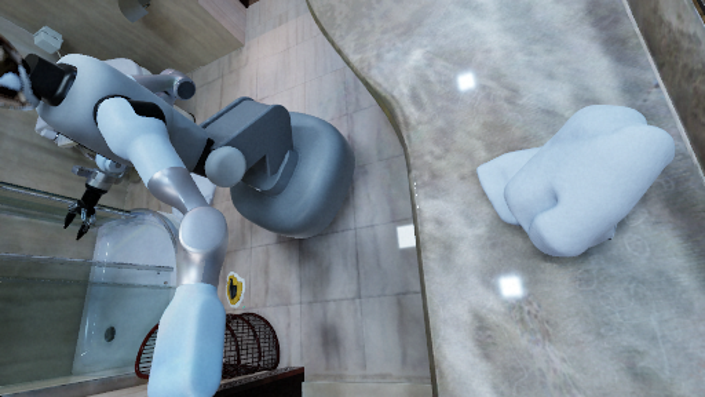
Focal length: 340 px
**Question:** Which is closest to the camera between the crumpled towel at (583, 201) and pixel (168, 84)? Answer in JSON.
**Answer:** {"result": "crumpled towel at (583, 201)"}

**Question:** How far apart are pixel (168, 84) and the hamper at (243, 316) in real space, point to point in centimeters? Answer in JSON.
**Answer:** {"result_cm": 102.2}

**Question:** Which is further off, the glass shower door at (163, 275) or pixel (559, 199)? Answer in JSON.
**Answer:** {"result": "glass shower door at (163, 275)"}

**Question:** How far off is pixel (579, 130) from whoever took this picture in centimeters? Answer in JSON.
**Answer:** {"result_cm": 39.1}

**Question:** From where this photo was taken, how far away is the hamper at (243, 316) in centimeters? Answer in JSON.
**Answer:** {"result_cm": 155.7}

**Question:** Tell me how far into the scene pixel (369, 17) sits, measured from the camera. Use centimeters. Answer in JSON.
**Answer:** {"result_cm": 77.7}

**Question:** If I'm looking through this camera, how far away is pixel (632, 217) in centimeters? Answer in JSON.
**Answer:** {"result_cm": 46.3}

